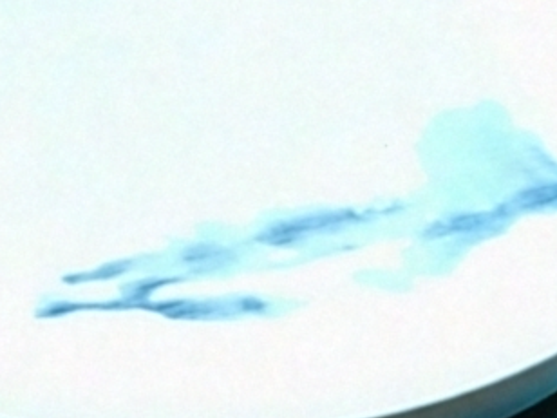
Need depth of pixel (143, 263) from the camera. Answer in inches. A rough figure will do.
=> 44 inches
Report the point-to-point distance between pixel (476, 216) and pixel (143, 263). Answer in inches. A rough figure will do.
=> 2 inches
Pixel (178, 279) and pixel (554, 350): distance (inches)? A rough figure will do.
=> 3 inches
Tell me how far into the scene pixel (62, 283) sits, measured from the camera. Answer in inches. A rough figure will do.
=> 43 inches
